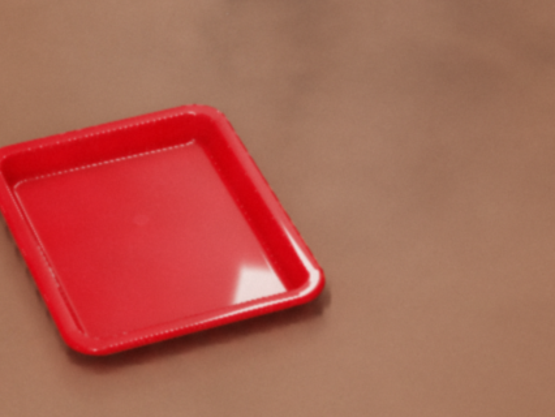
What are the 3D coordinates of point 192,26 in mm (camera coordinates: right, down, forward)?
(-95, -203, 2670)

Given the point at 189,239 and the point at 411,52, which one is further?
the point at 411,52

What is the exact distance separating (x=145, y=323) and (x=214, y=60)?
44.0 centimetres

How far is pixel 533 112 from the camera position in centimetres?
255.1

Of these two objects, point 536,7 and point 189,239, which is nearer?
point 189,239

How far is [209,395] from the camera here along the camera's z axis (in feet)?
7.25

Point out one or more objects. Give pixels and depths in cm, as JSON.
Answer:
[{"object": "red tray", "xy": [104, 222], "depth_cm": 239.7}]

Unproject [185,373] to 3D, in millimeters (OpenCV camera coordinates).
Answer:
(-86, 154, 2232)

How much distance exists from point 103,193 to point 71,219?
5.2 cm

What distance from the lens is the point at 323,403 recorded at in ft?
7.22

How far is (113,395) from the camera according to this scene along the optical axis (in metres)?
2.21

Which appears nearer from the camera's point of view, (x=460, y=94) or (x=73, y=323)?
(x=73, y=323)

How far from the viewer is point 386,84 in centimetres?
258.9

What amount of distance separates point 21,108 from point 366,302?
47.5 centimetres

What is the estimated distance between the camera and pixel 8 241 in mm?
2378

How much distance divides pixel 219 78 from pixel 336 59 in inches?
5.26

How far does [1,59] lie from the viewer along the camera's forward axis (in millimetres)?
2619

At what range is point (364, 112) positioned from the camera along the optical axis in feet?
8.36
